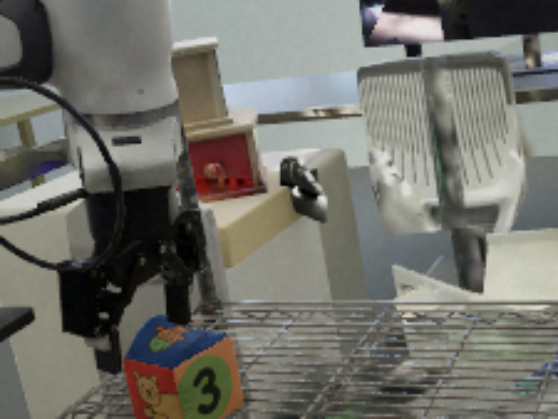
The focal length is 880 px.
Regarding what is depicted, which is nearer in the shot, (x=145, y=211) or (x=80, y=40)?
(x=80, y=40)

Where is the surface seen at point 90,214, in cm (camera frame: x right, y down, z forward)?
(-14.6, 0.4, 70.1)

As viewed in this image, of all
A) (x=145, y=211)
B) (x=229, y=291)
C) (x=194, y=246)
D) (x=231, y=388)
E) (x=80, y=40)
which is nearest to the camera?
(x=80, y=40)

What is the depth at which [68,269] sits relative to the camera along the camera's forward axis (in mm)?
654

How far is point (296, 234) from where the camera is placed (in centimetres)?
144.7

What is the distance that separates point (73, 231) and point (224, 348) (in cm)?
51.6

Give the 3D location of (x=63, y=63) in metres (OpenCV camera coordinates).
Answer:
(-0.156, -0.107, 0.653)

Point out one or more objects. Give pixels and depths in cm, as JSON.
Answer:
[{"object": "colourful cube", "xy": [189, 383], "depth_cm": 83.9}]

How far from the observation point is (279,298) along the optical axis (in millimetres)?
1388

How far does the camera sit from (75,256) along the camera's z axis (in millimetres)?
1325

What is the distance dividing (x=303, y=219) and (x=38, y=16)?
2.865 feet

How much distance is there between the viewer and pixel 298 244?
1454 millimetres

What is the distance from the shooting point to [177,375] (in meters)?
0.830

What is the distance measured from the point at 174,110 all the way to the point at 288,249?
0.760 meters

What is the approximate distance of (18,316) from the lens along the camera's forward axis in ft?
3.847

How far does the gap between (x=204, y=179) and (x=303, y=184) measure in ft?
0.514

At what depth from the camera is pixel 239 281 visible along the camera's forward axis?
4.213 feet

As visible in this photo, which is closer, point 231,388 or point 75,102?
point 75,102
